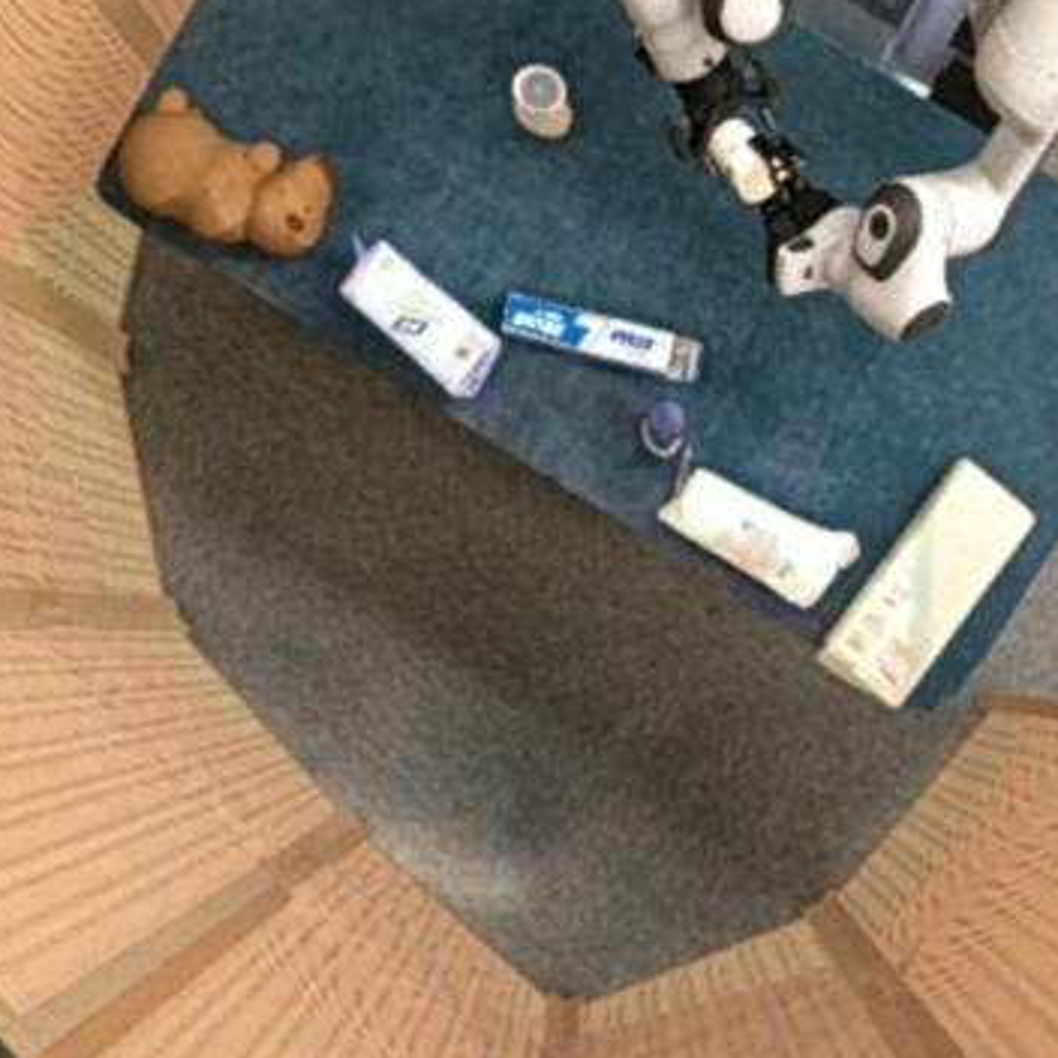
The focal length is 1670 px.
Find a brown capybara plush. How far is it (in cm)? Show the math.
Position in the image: (181, 178)
Edge pixels: (126, 134), (324, 225)
Size in pixels = √((324 - 126)² + (225 - 134)²) = 218 px
Physical size ≈ 28.2 cm
Depth = focal length × physical size / size in pixels = 1670 × 28.2 / 218 = 216.0 cm
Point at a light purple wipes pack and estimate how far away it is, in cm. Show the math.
Position in the image: (422, 317)
Edge pixels: (358, 261), (483, 375)
Size in pixels = √((483 - 358)² + (375 - 261)²) = 169 px
Physical size ≈ 22.2 cm
Depth = focal length × physical size / size in pixels = 1670 × 22.2 / 169 = 219.4 cm
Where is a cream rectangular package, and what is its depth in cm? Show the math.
Position in the image: (903, 602)
Edge pixels: (853, 684), (999, 487)
Size in pixels = √((999 - 853)² + (684 - 487)²) = 245 px
Physical size ≈ 32.3 cm
Depth = focal length × physical size / size in pixels = 1670 × 32.3 / 245 = 220.2 cm
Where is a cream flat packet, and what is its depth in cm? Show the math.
Position in the image: (761, 530)
Edge pixels: (676, 490), (835, 576)
Size in pixels = √((835 - 676)² + (576 - 490)²) = 181 px
Physical size ≈ 24.3 cm
Depth = focal length × physical size / size in pixels = 1670 × 24.3 / 181 = 224.2 cm
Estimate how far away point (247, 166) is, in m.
2.197
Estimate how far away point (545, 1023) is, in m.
2.797
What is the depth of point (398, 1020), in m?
2.180
